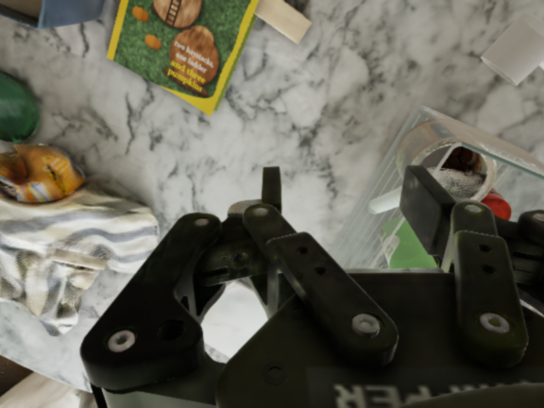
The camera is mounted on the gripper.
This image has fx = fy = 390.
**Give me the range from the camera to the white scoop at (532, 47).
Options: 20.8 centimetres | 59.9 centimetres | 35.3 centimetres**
35.3 centimetres

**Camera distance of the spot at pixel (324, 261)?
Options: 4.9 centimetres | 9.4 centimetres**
9.4 centimetres

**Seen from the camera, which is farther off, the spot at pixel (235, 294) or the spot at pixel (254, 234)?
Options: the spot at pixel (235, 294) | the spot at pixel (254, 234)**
the spot at pixel (235, 294)

